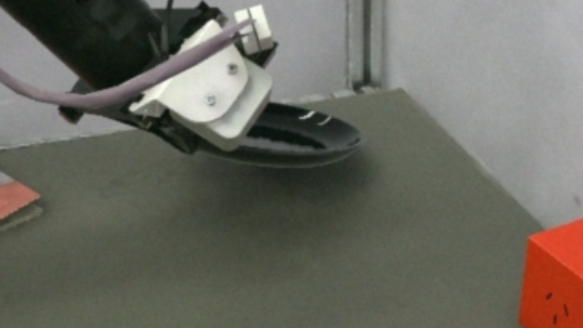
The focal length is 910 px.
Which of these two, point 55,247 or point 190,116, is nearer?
point 190,116

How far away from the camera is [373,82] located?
0.88m

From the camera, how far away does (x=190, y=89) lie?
45.4 cm

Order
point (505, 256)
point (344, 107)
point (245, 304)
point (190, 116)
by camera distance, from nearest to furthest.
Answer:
point (190, 116) < point (245, 304) < point (505, 256) < point (344, 107)

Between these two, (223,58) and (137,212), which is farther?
(137,212)

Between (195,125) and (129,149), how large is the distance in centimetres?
28.6

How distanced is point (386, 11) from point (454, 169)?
0.722 feet

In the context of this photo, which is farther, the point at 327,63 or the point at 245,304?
the point at 327,63

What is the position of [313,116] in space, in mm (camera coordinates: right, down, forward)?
(18, -37, 721)

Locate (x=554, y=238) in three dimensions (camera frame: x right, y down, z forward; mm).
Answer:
(145, 41, 499)

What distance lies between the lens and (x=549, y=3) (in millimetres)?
577

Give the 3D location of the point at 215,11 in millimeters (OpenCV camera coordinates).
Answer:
(-42, -86, 516)

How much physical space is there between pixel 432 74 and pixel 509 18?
0.15 meters

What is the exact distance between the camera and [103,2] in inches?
19.22

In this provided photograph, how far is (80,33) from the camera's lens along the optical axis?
0.49 m

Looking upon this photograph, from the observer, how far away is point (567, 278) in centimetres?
47.8

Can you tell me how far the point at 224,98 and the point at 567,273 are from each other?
0.662 feet

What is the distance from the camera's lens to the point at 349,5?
84.5 cm

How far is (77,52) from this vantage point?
0.50 metres

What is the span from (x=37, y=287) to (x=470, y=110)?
0.35 m

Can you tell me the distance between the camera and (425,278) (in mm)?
574

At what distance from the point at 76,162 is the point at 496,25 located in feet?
1.10

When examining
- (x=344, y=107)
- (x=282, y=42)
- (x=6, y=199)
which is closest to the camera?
(x=6, y=199)
